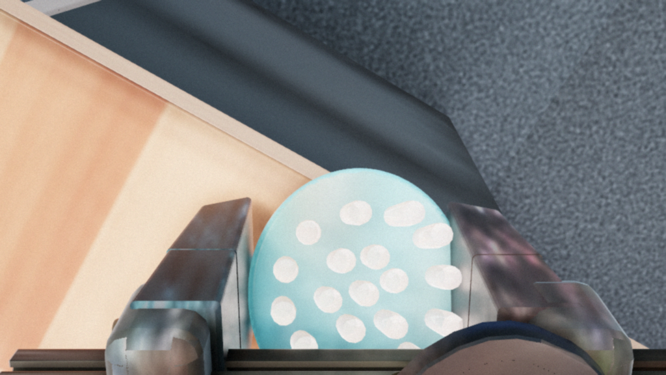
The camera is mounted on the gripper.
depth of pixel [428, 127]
23.5 inches.
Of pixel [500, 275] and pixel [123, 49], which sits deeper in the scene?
Pixel [123, 49].
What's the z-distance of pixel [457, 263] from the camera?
5.2 inches.
